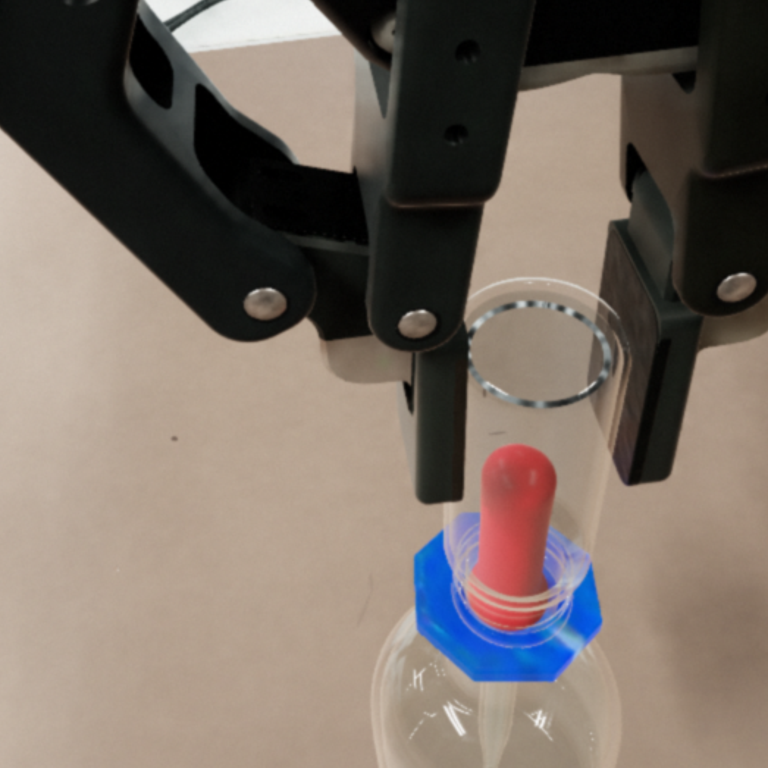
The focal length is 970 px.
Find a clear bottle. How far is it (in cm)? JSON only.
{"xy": [458, 724], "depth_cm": 20.4}
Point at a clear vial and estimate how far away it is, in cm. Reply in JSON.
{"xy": [542, 384], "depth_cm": 13.4}
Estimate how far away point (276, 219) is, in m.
0.115
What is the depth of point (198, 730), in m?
0.282
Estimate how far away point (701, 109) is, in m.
0.099
